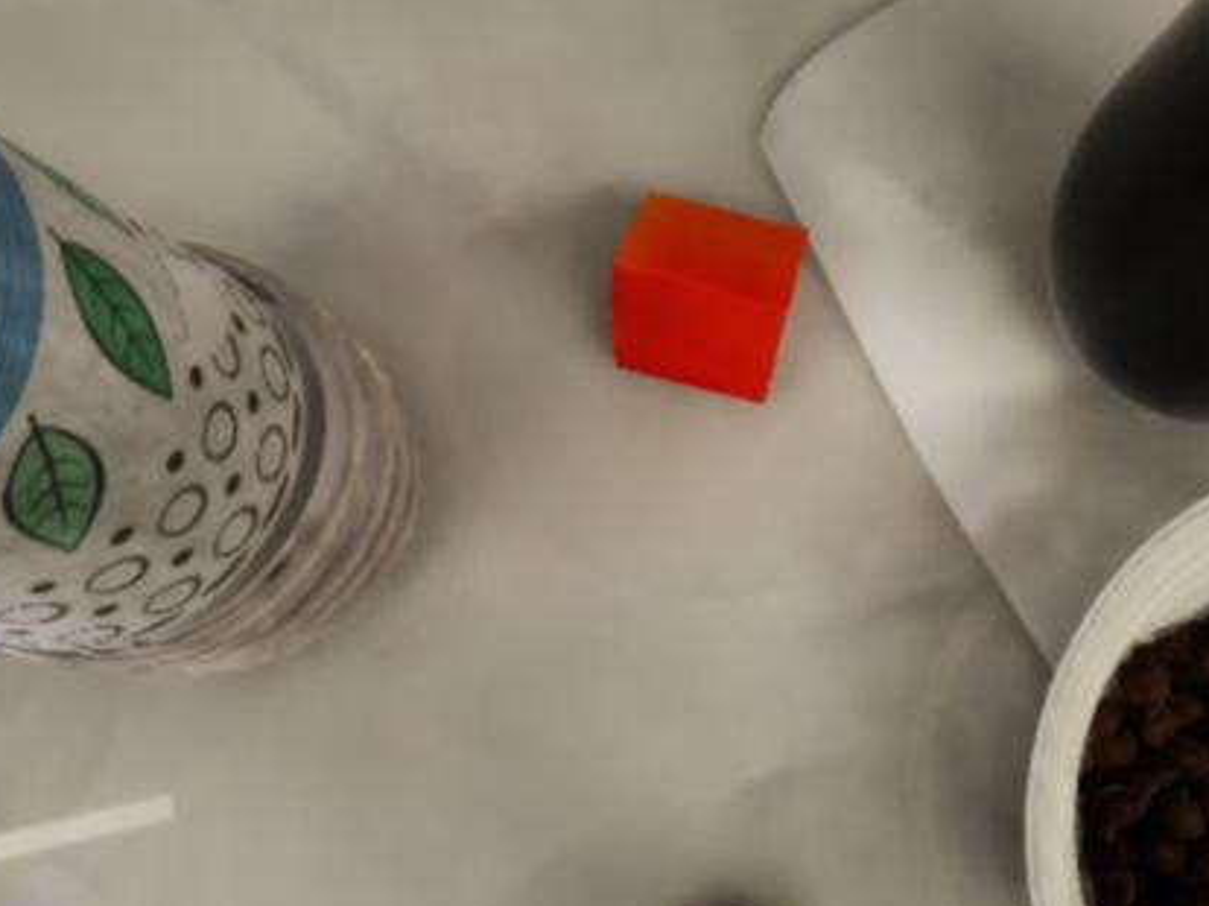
(1) gripper aperture needed for the red block at [687, 290]?
Solution: 0.040m
